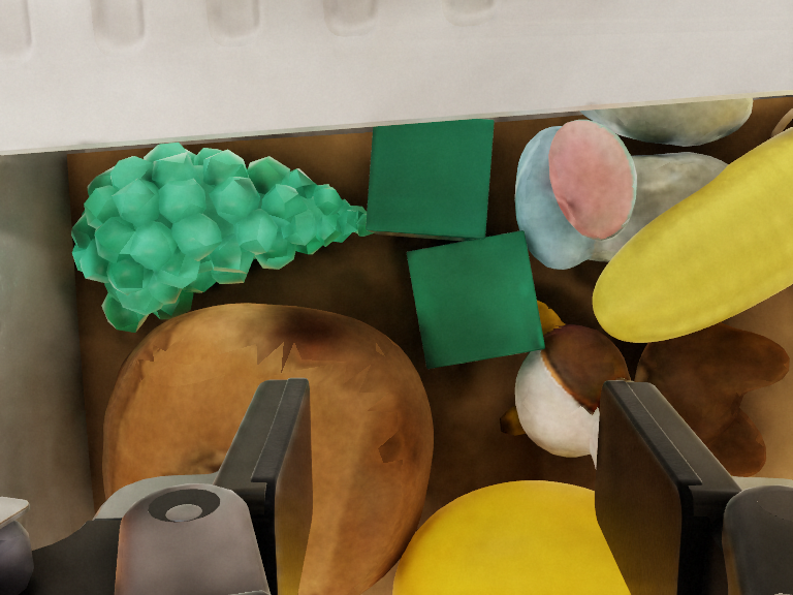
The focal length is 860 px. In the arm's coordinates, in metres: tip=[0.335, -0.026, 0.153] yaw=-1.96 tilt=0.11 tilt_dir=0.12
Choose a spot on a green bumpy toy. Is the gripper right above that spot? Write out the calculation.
Green bumpy toy: pixel (207, 235)
Going straight down, the gripper lands at: (449, 344)
Error right in the image: about -0.057 m
Error up in the image: about 0.026 m
Image right, in the arm's axes = (cos(yaw), sin(yaw)) = (cos(-1.96), sin(-1.96)) = (-0.379, -0.925)
Image up, in the arm's axes = (-sin(yaw), cos(yaw)) = (0.925, -0.379)
Move = error right * image right + error up * image up = -0.057 * (-0.379, -0.925) + 0.026 * (0.925, -0.379) = (0.046, 0.043) m
Target = tip + move = (0.335, -0.026) + (0.046, 0.043) = (0.381, 0.017) m
Length of the move = sqrt(0.046^2 + 0.043^2) = 0.063 m
Lined up (within 0.02 m)? 0.063 >= 0.02, so no
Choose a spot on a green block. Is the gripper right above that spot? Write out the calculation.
Green block: pixel (481, 284)
Going straight down, the gripper lands at: (449, 344)
Error right in the image: about 0.008 m
Error up in the image: about 0.015 m
Image right, in the arm's axes = (cos(yaw), sin(yaw)) = (cos(-1.96), sin(-1.96)) = (-0.379, -0.925)
Image up, in the arm's axes = (-sin(yaw), cos(yaw)) = (0.925, -0.379)
Move = error right * image right + error up * image up = 0.008 * (-0.379, -0.925) + 0.015 * (0.925, -0.379) = (0.011, -0.013) m
Target = tip + move = (0.335, -0.026) + (0.011, -0.013) = (0.346, -0.039) m
Length of the move = sqrt(0.011^2 + (-0.013)^2) = 0.017 m
Lined up (within 0.02 m)? 0.017 < 0.02, so yes
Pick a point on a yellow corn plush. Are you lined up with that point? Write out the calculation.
Yellow corn plush: pixel (731, 261)
Going straight down, the gripper lands at: (449, 344)
Error right in the image: about 0.062 m
Error up in the image: about 0.022 m
Image right, in the arm's axes = (cos(yaw), sin(yaw)) = (cos(-1.96), sin(-1.96)) = (-0.379, -0.925)
Image up, in the arm's axes = (-sin(yaw), cos(yaw)) = (0.925, -0.379)
Move = error right * image right + error up * image up = 0.062 * (-0.379, -0.925) + 0.022 * (0.925, -0.379) = (-0.003, -0.066) m
Target = tip + move = (0.335, -0.026) + (-0.003, -0.066) = (0.332, -0.092) m
Length of the move = sqrt((-0.003)^2 + (-0.066)^2) = 0.066 m
Lined up (within 0.02 m)? 0.066 >= 0.02, so no
